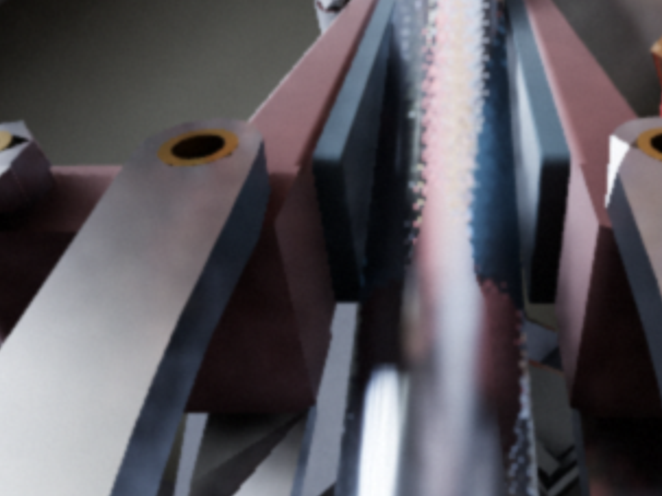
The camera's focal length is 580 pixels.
[request] Camera distance of the long steel ladle at (451, 457)?
[reply] 5 cm
[request] Between the point at (191, 416) and the point at (383, 296), what's closest to the camera?
[reply] the point at (383, 296)
[request] Compute the norm of the vector from the point at (38, 396) to the long steel ladle at (451, 457).
[reply] 3 cm
